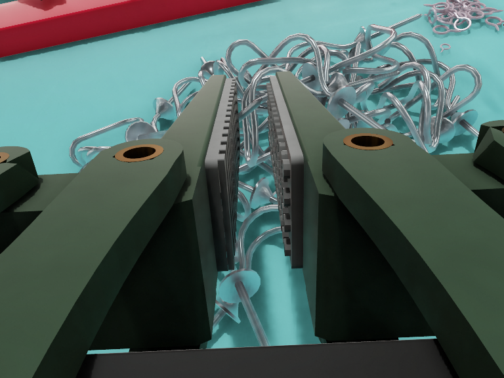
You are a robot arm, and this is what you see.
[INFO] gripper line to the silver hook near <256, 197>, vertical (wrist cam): down by 1.3 inches
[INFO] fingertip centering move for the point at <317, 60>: right by 1.0 inches, up by 0.4 inches
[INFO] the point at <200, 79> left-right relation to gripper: left
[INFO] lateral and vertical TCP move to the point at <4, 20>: left by 6.2 inches, up by 0.7 inches
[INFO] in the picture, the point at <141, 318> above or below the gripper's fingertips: below
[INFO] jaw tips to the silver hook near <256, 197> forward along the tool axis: 0.2 inches
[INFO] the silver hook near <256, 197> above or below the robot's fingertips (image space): below
